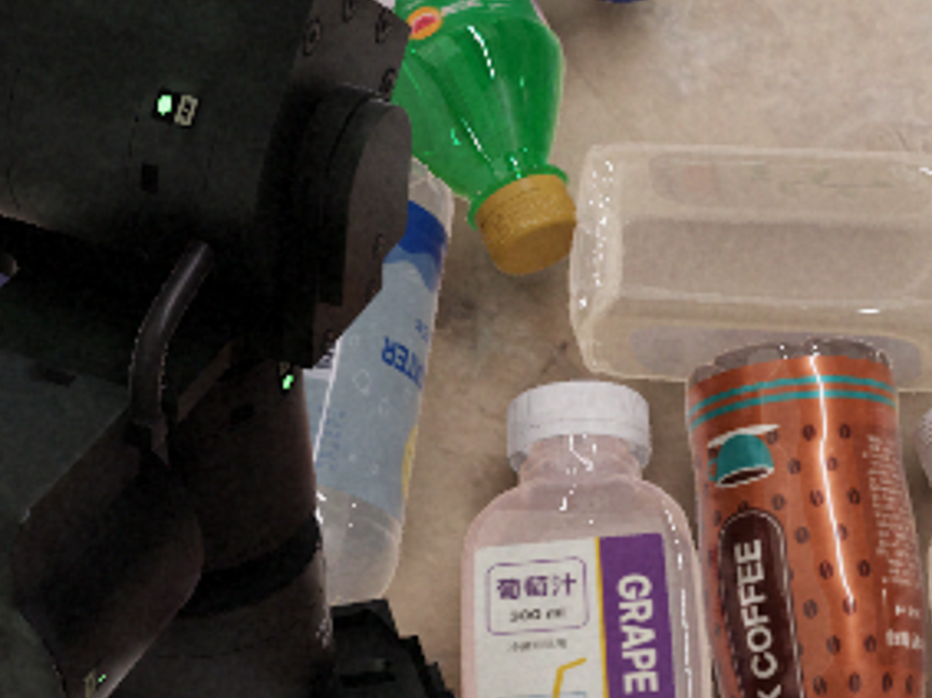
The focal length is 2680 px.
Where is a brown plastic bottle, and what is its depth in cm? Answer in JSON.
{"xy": [815, 482], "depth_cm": 70.6}
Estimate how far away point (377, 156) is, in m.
0.535
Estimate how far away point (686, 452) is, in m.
0.781
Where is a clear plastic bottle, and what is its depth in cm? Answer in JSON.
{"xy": [706, 255], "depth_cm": 74.5}
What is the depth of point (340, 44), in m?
0.537
